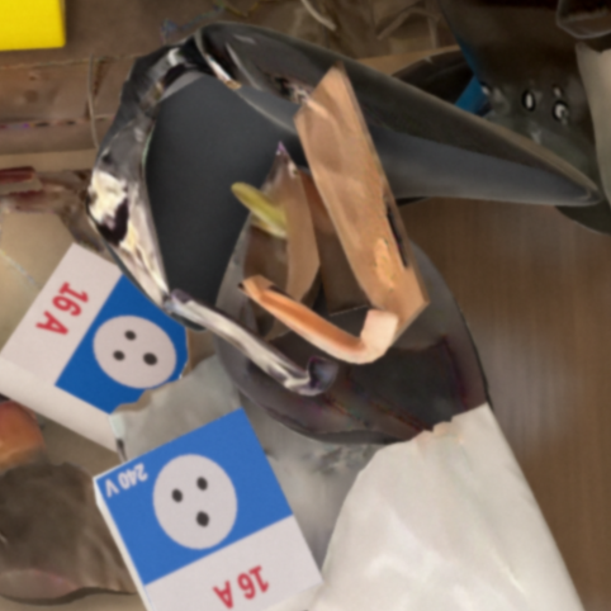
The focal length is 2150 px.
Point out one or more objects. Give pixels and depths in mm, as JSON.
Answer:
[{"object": "large socket carton", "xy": [170, 535], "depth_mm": 836}, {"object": "paint brush", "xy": [52, 553], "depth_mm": 986}, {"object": "white paper bag", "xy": [426, 582], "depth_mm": 806}, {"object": "dark glossy packaging", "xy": [285, 193], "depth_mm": 854}]

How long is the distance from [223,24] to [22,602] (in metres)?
0.31

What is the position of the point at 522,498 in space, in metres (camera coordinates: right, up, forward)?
(0.079, -0.070, 0.786)

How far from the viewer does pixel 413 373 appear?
83.4 cm

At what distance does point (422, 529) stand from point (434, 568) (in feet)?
0.05

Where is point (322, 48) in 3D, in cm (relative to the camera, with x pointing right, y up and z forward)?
(0.7, 9.9, 83.0)

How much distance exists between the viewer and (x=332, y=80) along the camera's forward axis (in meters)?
0.81

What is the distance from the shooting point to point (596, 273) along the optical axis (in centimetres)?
93.8

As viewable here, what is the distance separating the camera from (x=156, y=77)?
844mm

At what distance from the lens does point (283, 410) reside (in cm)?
84.9

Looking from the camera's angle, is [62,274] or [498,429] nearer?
[498,429]

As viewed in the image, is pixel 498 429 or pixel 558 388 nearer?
pixel 498 429

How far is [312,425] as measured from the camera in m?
0.84

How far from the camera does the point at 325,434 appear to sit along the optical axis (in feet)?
2.75

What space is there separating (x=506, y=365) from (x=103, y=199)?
193 millimetres

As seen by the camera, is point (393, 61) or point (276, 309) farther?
point (393, 61)

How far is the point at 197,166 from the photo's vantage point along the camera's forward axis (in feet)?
2.84

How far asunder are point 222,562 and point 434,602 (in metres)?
0.09
